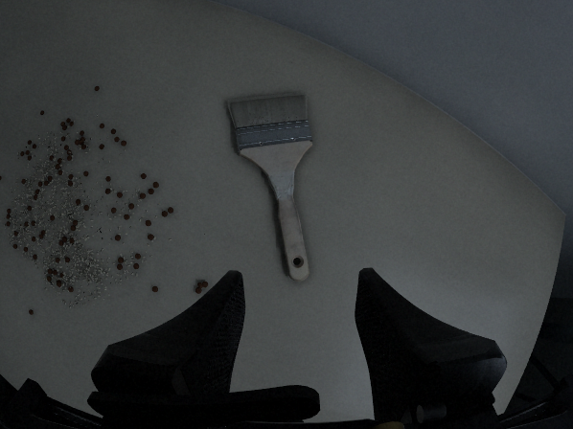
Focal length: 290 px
<question>Distance from the paint brush at [261, 121] to the point at [133, 221]? A rough figure will do. Tell me briefly.</question>
<answer>Looks like 20 centimetres.</answer>
<question>What's the 3D distance the point at [526, 282] to the point at [191, 294]? A rough figure will do. Tell me briefly.</question>
<answer>Just about 54 centimetres.</answer>
<question>Checking: how far is the point at [180, 102] from the point at [20, 167]? A rough figure will do. Tell me briefly.</question>
<answer>They're about 27 centimetres apart.</answer>
<question>Length of the straight line joining the point at [156, 404] and the point at [309, 247]? A rough figure will do. Tell me briefly.</question>
<answer>About 31 centimetres, straight-line.</answer>
<question>I want to know how far the point at [309, 247] is from the camera. A rough figure will do. Tell me briefly.</question>
<answer>Maybe 35 centimetres.</answer>
<question>Tell me if the paint brush at [261, 121] is nearer to the camera than 60 centimetres. True or false?</question>
<answer>True</answer>
<question>Could you estimate how far the point at [526, 282] is from the camera? A rough figure will do. Tell me briefly.</question>
<answer>The point at [526, 282] sits about 39 centimetres away.</answer>
